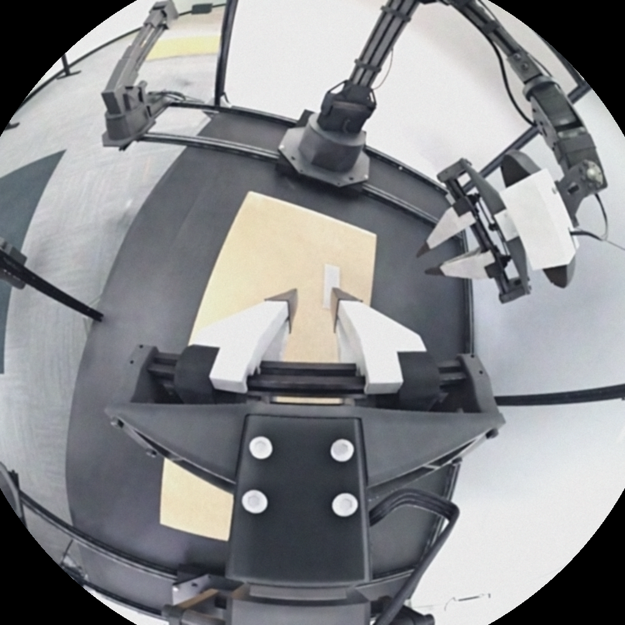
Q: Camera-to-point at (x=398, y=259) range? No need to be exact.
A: approx. 49 centimetres
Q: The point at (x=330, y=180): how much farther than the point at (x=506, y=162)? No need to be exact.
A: approx. 34 centimetres
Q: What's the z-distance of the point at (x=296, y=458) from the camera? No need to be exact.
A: approx. 5 centimetres
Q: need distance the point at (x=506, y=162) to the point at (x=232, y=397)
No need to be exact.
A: approx. 19 centimetres
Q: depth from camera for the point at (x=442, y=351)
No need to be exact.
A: approx. 47 centimetres
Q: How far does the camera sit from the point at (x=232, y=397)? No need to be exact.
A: approx. 7 centimetres
